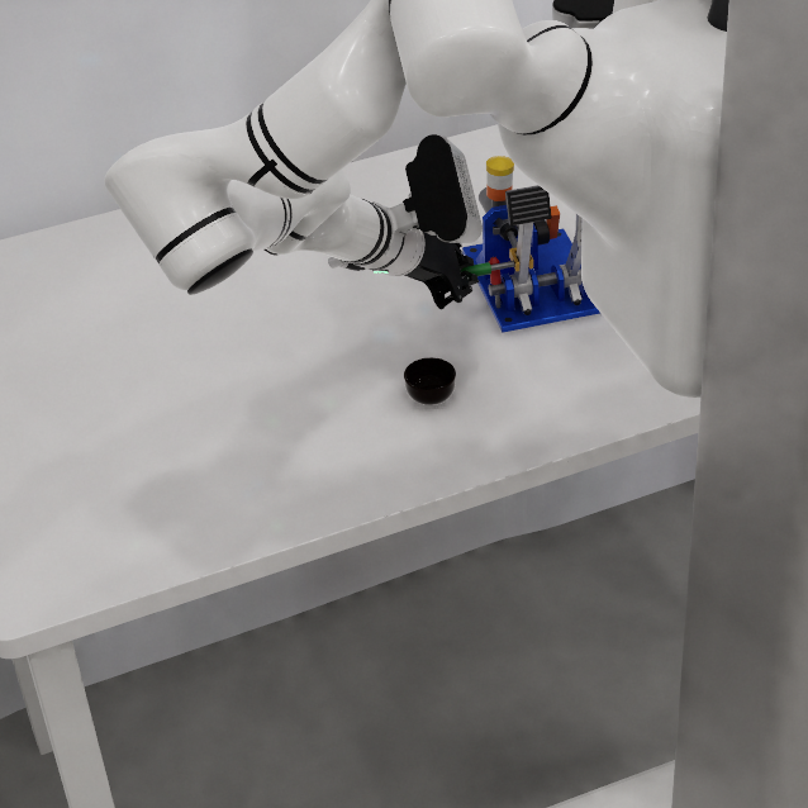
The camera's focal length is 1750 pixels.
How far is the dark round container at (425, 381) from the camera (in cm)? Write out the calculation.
Real span ≈ 5.0 cm
Edges: (404, 381), (455, 381)
Span in the image = 455 − 404 = 51 px
Distance = focal length × real span ÷ span in the image = 1750 × 5.0 ÷ 51 = 171.6 cm
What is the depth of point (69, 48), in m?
1.848
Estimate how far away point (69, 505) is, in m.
1.611
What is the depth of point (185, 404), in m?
1.718
